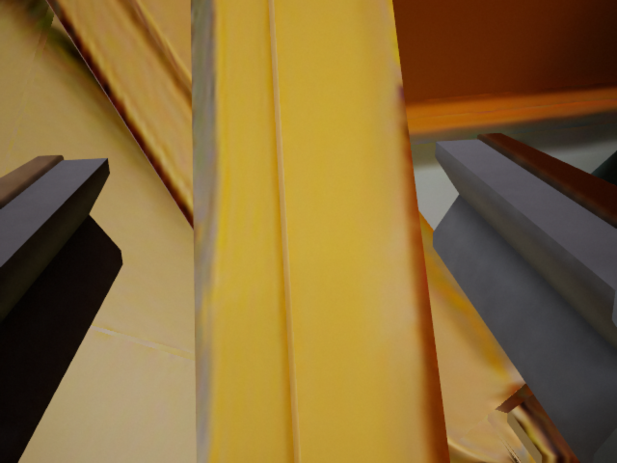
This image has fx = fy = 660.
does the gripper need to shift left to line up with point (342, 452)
No

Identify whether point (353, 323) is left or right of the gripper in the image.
Point (353, 323)? right.

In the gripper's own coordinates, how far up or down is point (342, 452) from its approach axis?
Go 7.2 cm down.

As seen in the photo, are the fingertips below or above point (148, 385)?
In the photo, the fingertips are above point (148, 385).

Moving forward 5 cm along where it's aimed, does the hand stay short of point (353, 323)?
No

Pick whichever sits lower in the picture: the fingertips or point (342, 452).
Point (342, 452) is lower in the picture.

